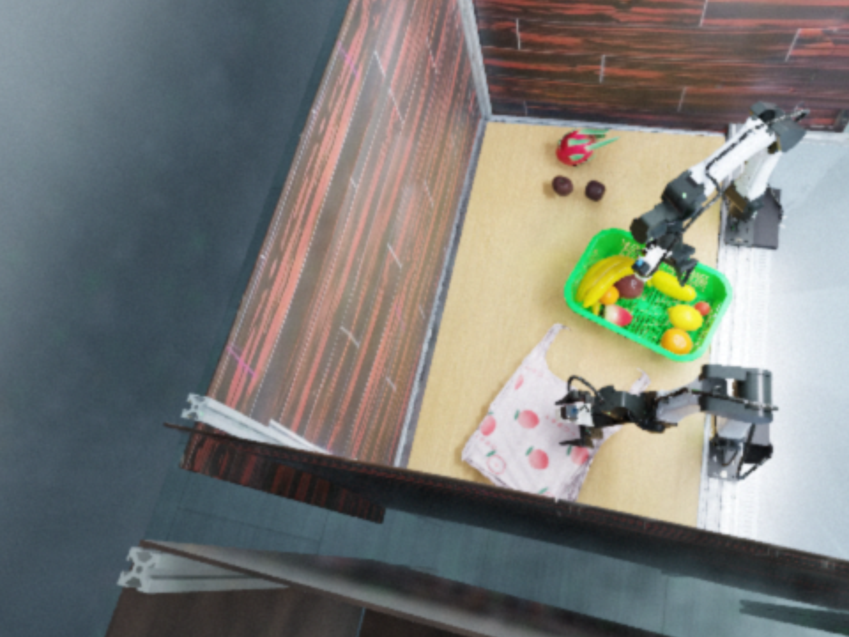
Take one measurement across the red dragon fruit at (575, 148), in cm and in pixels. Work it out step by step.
Actual size: about 14.6 cm
Endpoints: (560, 160), (601, 129)
Apparent size = sqrt((601 - 560)^2 + (160 - 129)^2) = 51 px
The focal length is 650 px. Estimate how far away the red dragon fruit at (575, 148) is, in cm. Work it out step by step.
Depth = focal length * actual size / apparent size = 650 * 14.6 / 51 = 186.1 cm
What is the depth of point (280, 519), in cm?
243.6
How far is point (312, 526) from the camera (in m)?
2.405
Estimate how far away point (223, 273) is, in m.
2.783
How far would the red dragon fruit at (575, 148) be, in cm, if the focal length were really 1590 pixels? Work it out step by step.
Depth = focal length * actual size / apparent size = 1590 * 14.6 / 51 = 455.2 cm
